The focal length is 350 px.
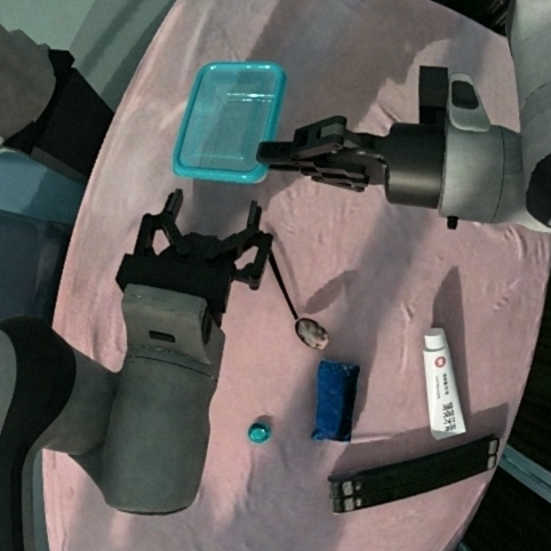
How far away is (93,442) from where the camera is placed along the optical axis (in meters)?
0.250

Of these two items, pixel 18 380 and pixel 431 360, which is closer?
pixel 18 380

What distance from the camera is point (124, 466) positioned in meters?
0.223

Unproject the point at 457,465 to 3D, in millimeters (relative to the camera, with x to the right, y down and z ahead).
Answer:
(262, 292, 420)

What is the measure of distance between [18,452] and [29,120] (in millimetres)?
448

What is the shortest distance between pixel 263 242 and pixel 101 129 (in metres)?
0.463

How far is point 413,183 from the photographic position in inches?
10.01

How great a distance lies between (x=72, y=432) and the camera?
0.725ft

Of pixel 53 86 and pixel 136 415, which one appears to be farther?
pixel 53 86

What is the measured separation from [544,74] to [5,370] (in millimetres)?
389

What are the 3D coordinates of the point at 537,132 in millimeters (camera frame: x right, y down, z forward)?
(152, -82, 151)

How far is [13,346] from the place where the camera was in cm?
18.9

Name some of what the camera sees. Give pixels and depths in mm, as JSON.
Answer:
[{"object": "black folded stand", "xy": [445, 473], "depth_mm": 420}, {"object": "spoon", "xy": [316, 334], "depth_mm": 421}, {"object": "white toothpaste tube", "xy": [448, 402], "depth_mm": 422}, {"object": "turquoise-rimmed lid", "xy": [241, 121], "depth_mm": 339}, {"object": "small blue packet", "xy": [340, 421], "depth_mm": 402}]

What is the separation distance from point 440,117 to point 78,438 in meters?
0.408

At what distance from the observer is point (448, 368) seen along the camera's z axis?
41.1 centimetres

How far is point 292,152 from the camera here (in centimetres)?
28.4

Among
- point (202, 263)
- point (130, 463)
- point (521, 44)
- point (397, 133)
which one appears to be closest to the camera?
point (521, 44)

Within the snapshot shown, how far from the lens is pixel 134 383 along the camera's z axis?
0.260 m
